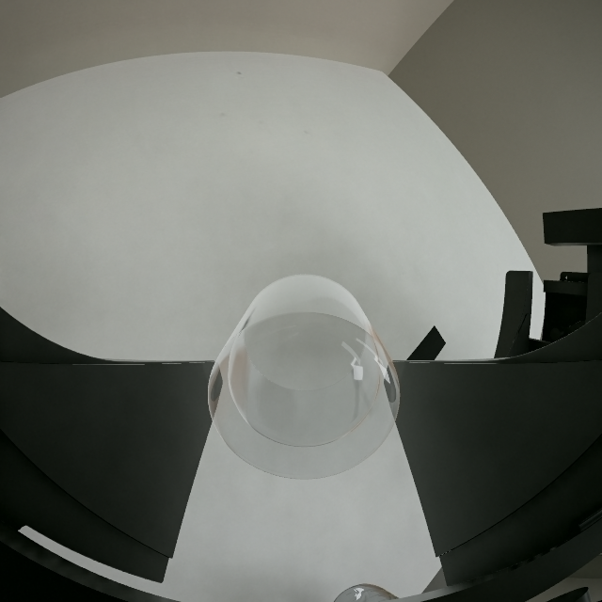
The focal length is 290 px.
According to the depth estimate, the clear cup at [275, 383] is 3 inches from the camera.
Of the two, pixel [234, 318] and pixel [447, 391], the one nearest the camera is pixel [447, 391].
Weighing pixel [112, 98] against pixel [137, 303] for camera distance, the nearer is pixel [137, 303].
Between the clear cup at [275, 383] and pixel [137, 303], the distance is 6 inches.
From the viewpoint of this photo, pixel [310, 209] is 12 inches away.
